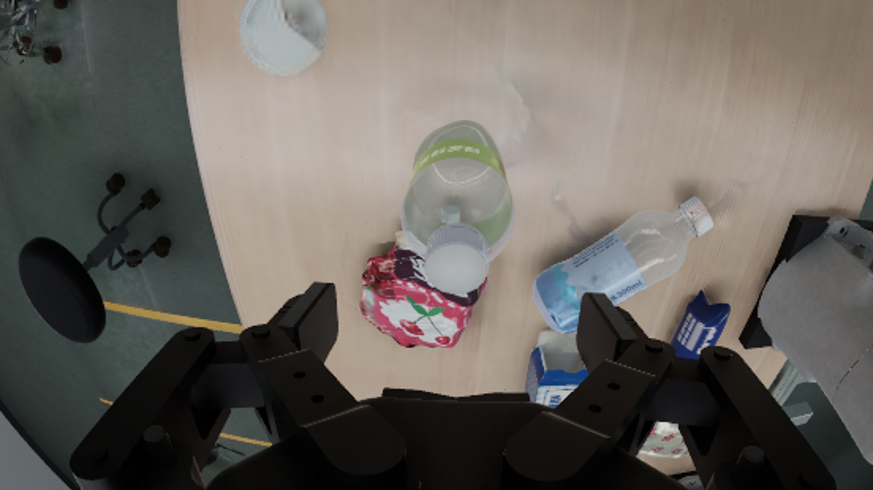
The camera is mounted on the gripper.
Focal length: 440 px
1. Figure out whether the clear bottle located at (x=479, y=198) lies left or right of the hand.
Right
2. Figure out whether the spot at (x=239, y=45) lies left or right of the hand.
Left
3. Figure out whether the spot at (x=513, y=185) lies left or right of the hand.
Right
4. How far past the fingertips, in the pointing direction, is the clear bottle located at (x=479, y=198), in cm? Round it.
About 8 centimeters
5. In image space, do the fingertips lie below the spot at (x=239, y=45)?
Yes
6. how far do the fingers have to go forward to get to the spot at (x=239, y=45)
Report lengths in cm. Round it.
About 18 centimeters
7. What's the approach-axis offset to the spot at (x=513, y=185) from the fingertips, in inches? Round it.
About 8 inches
